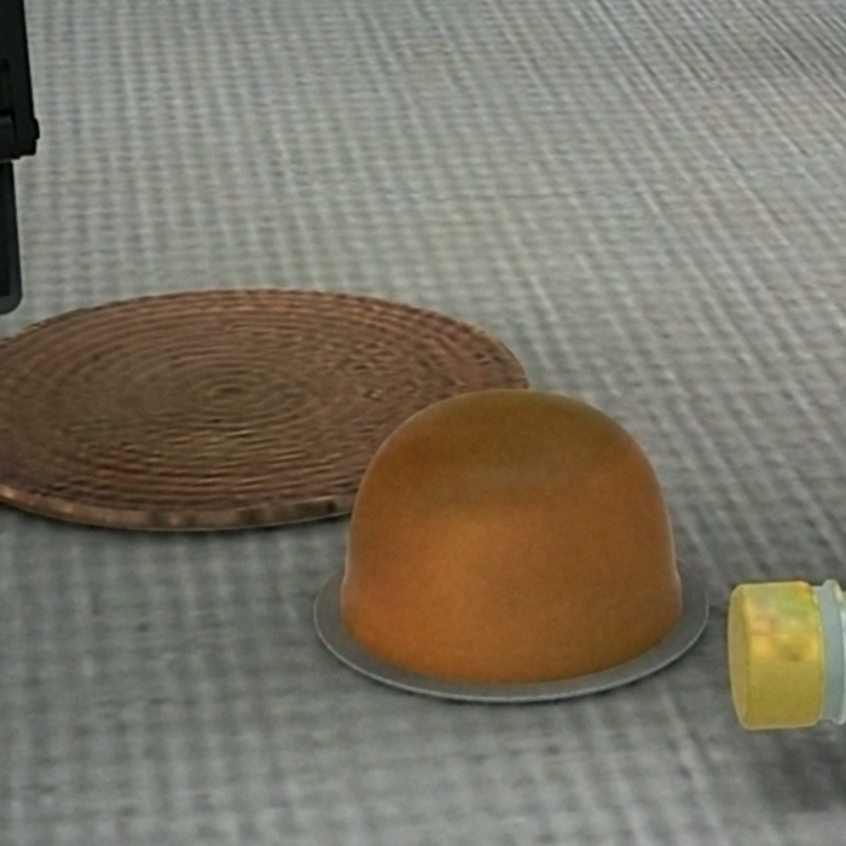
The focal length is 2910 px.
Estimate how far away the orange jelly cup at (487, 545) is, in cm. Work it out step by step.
True size ≈ 7.4 cm
Edge pixels: (347, 545), (674, 545)
Size in the image = 674 − 347 = 327 px
Depth = focal length × true size / size in the image = 2910 × 7.4 / 327 = 65.9 cm
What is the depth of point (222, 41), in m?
1.130
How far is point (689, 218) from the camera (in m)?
0.938
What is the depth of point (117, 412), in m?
0.773
